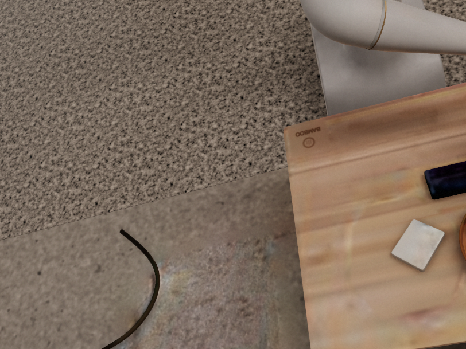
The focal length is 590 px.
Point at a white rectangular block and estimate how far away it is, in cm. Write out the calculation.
Location: (428, 239)
Edges: (406, 264), (429, 225)
Size in the image = sqrt((429 - 406)^2 + (264 - 225)^2) = 45 px
Real size: about 9.7 cm
Depth = focal length * real size / size in the image = 590 * 9.7 / 45 = 127.2 cm
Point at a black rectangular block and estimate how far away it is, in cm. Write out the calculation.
Location: (447, 182)
Edges: (455, 163), (462, 193)
Size in the image = sqrt((462 - 455)^2 + (193 - 163)^2) = 31 px
Real size: about 6.8 cm
Depth = focal length * real size / size in the image = 590 * 6.8 / 31 = 129.4 cm
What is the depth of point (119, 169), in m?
2.153
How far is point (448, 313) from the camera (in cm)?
116.9
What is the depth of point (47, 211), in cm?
215.1
